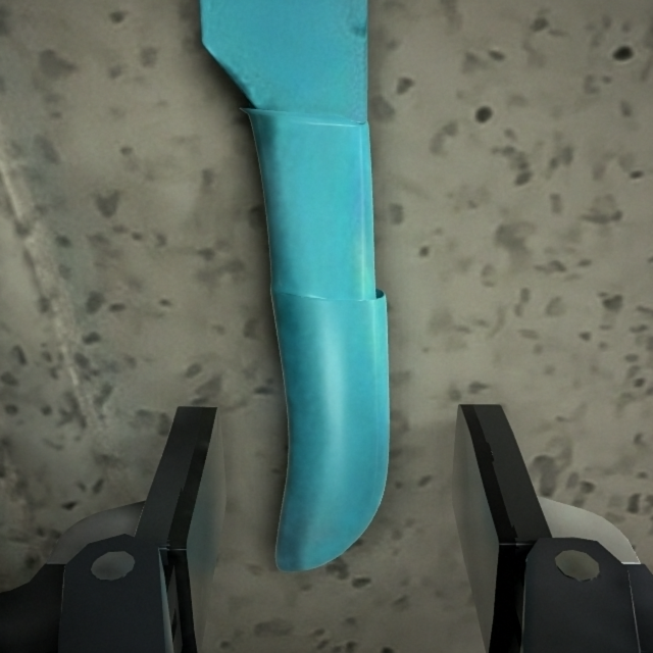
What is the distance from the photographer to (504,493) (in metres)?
0.105

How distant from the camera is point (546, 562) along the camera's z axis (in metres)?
0.088

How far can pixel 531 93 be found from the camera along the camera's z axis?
0.135 m

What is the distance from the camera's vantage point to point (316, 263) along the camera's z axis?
0.134 meters

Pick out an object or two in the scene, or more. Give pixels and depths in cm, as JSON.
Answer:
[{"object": "blue knife", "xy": [325, 259], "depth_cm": 13.4}]

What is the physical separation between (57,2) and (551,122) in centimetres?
9.4

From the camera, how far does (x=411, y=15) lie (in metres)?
0.132

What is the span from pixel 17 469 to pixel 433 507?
0.092 m

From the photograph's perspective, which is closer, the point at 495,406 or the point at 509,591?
the point at 509,591

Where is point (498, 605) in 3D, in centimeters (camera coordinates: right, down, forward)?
(2.4, 3.8, 10.0)

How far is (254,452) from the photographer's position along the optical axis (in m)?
0.158

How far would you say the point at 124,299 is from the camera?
0.150 m

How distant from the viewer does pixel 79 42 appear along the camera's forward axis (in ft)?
0.447

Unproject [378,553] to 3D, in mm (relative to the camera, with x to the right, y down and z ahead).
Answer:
(12, 51, 163)

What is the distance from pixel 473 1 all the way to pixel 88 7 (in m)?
0.071

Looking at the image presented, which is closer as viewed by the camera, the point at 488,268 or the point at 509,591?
the point at 509,591

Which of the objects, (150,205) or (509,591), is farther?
(150,205)
